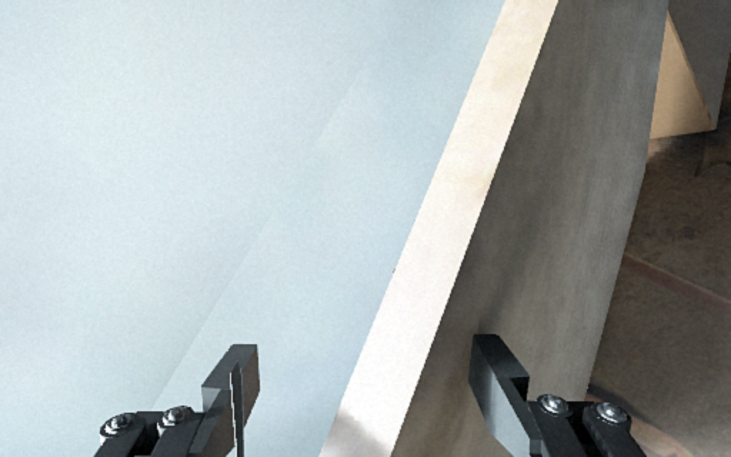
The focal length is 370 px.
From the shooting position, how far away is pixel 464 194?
0.302ft

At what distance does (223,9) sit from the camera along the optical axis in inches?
24.05

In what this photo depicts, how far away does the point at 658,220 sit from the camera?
52.0 centimetres

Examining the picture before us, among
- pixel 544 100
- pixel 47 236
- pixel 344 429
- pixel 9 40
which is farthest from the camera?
pixel 47 236

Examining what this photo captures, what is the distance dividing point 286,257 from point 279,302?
10.8 cm

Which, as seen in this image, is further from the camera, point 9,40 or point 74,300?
point 74,300

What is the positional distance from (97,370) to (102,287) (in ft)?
0.582

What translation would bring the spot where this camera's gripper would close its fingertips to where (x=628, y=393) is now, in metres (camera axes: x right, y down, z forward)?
(0.327, 0.166, 0.358)

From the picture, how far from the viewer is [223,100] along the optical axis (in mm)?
655

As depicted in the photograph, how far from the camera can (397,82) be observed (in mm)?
784

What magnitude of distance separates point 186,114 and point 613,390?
2.490 feet

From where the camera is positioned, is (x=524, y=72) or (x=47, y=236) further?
(x=47, y=236)

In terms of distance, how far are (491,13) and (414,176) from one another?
0.392 m

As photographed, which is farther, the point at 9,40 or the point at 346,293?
the point at 346,293

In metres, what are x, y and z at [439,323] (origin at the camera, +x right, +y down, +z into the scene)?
(0.016, 0.021, 0.083)

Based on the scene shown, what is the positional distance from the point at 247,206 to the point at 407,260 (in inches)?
27.08

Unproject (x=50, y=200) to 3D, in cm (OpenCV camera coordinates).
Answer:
(-50.6, -4.5, 59.8)

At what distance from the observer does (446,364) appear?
91 mm

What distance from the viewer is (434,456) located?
3.84 inches

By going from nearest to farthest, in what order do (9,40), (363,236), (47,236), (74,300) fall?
(9,40) → (47,236) → (74,300) → (363,236)

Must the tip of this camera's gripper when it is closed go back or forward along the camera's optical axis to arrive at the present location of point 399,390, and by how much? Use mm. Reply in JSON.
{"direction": "back", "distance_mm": 22}

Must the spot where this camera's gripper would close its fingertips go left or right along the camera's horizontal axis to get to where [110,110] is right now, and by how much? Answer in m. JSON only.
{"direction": "left", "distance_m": 0.405}

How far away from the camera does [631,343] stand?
0.481m

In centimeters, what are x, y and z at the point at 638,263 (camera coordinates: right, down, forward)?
(37.8, 4.8, 51.5)

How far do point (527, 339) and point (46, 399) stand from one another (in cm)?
89.8

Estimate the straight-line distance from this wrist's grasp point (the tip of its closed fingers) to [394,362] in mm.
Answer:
21

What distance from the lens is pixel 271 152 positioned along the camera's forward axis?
720 millimetres
